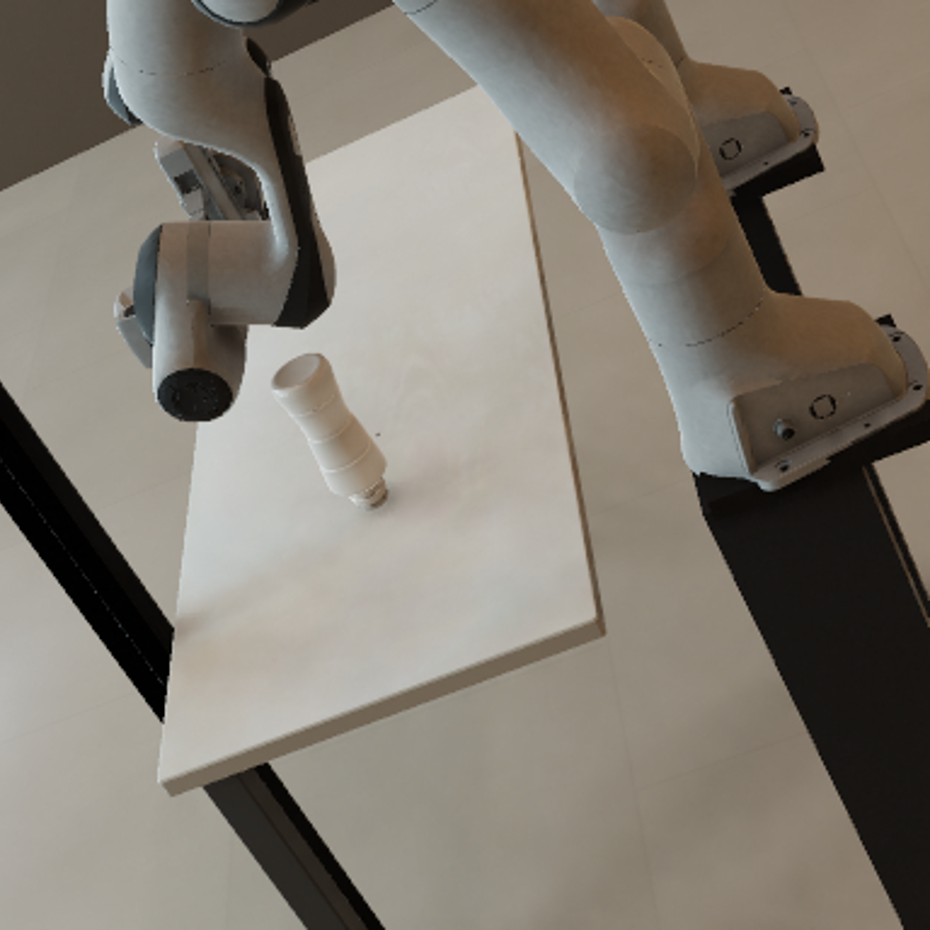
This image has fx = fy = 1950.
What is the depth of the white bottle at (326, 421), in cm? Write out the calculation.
Real size: about 18.3 cm
Opposite edges: (290, 361), (378, 506)
Apparent size = sqrt((378 - 290)^2 + (506 - 361)^2) = 170 px
Depth = focal length * real size / apparent size = 1950 * 18.3 / 170 = 209.9 cm
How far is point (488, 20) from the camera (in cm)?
147.6
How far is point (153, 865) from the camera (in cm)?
290.3
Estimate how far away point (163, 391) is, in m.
1.79
